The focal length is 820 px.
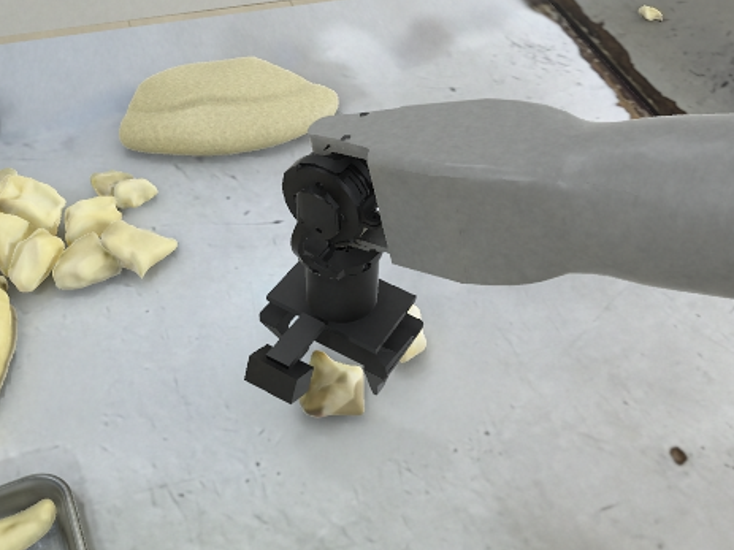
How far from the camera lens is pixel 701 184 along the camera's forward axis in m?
0.428

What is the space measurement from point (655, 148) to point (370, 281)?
0.247 meters

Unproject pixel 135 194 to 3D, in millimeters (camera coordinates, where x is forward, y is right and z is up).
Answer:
(925, -258, 90)

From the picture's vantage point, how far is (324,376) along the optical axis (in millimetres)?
744

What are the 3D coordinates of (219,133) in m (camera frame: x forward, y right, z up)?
(0.980, -0.175, 0.167)

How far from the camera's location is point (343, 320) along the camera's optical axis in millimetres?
643

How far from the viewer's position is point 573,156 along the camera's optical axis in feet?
1.538

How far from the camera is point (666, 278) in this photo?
460 millimetres

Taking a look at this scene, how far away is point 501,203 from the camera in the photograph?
1.563 ft

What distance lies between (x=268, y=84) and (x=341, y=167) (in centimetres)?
53.2

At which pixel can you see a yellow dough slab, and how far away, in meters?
(184, 122), 0.979 meters

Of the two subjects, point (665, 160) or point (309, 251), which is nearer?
point (665, 160)

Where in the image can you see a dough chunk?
(122, 241)

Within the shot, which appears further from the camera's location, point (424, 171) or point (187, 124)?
point (187, 124)

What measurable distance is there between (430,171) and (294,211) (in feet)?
0.421

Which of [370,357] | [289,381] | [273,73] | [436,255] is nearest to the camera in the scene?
[436,255]

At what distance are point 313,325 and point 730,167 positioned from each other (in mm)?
317

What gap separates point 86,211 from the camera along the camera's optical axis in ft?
2.858

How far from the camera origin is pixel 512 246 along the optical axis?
0.494m
